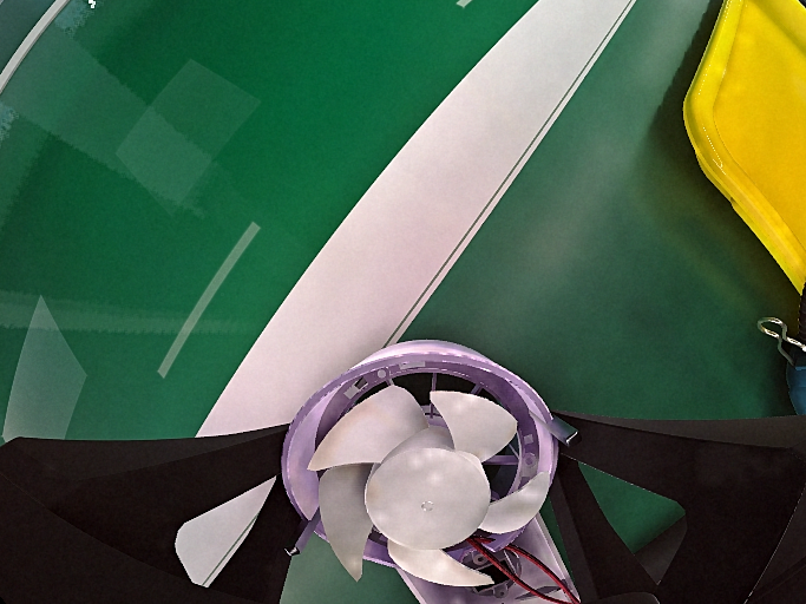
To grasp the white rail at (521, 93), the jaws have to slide right.
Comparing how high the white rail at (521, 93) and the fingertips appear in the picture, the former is higher.
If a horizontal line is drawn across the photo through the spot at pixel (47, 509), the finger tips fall above it.
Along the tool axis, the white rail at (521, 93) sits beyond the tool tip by 2.0 in.
